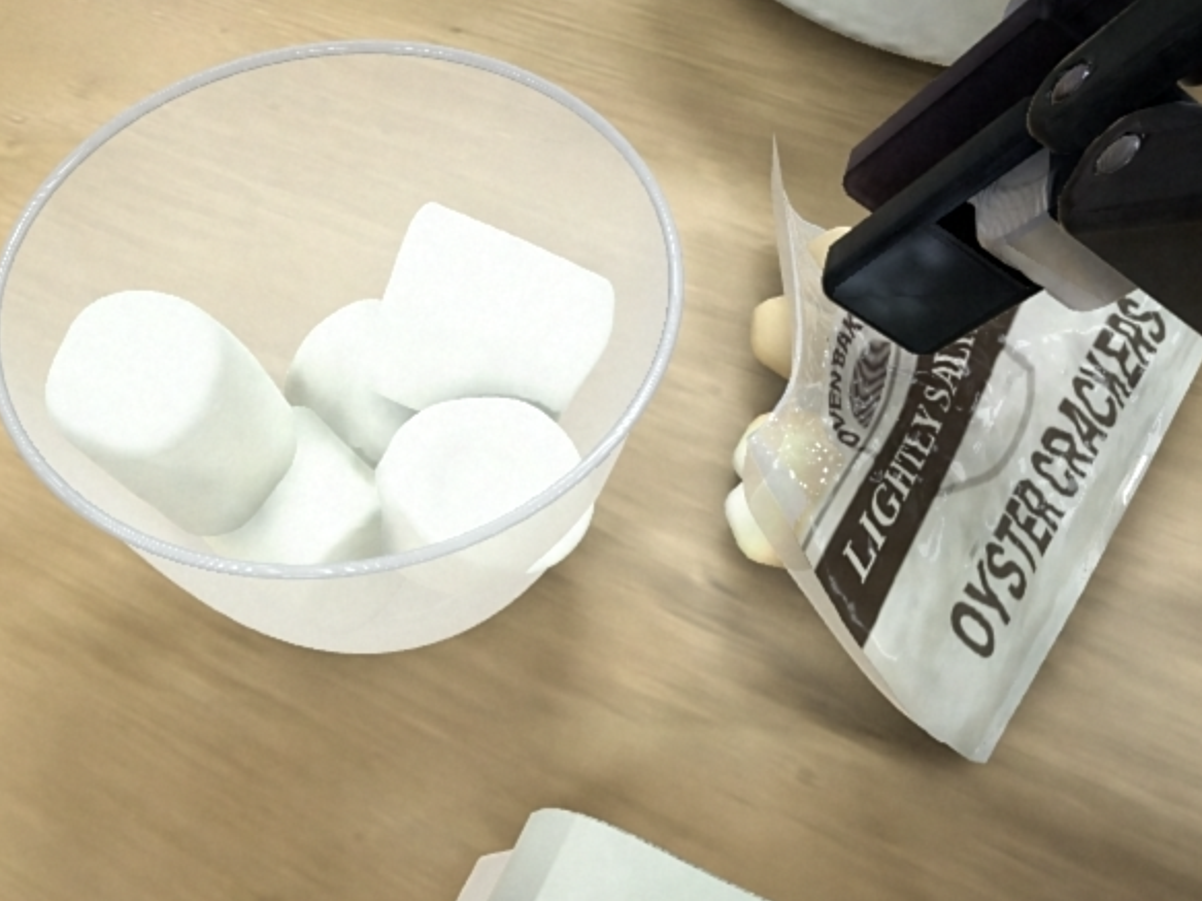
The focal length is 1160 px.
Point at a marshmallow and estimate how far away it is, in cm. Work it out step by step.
Position in the image: (104, 398)
Opposite edges: (70, 326), (276, 486)
Size in the image = √((276 - 70)² + (486 - 326)²) = 261 px
Real size ≈ 3.7 cm
Depth = focal length × real size / size in the image = 1160 × 3.7 / 261 = 16.4 cm
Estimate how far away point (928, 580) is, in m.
0.176
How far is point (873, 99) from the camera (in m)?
0.258
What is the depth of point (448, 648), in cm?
19.6
